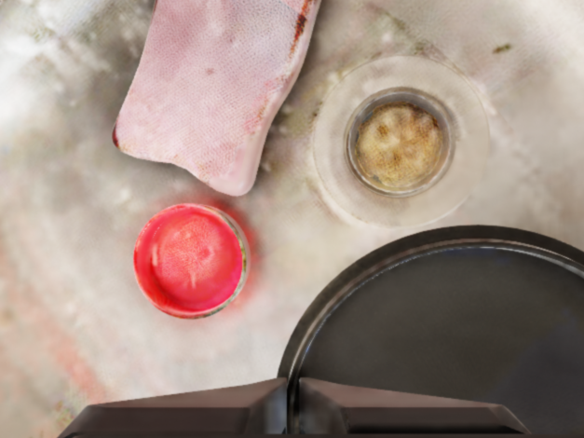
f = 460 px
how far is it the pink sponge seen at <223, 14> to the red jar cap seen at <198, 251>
~111 mm
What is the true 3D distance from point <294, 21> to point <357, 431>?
~188 mm
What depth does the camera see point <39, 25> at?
~221 mm
